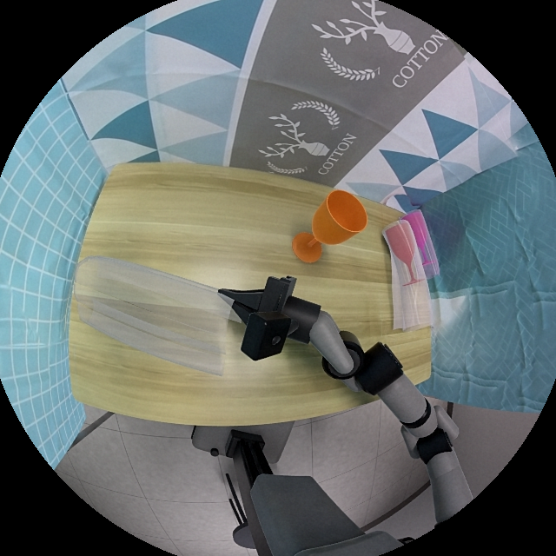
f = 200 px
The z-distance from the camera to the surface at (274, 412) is 35 cm.
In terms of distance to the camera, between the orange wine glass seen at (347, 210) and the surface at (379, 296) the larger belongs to the surface at (379, 296).
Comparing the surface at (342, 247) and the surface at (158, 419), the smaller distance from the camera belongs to the surface at (158, 419).
